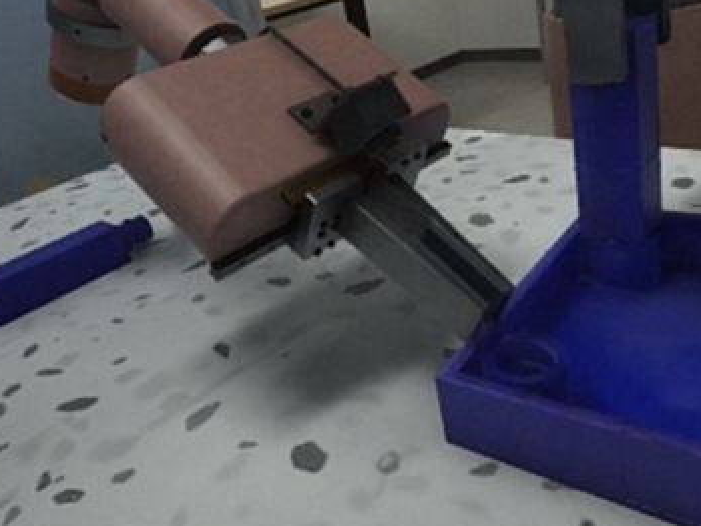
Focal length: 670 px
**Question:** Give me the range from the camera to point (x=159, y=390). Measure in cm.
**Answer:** 34.7 cm or so.

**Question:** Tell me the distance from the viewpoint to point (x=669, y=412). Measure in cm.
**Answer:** It's about 25.5 cm away.

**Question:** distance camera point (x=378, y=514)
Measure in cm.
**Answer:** Estimated at 25.0 cm.

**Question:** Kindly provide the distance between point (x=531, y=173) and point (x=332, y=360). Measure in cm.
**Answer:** Estimated: 24.5 cm.

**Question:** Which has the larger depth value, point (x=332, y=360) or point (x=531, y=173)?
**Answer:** Point (x=531, y=173) is deeper.

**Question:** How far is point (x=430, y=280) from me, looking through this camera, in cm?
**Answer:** The camera is 26.8 cm from point (x=430, y=280).

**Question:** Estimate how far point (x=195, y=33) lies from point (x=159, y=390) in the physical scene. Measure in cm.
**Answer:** Around 17.9 cm.

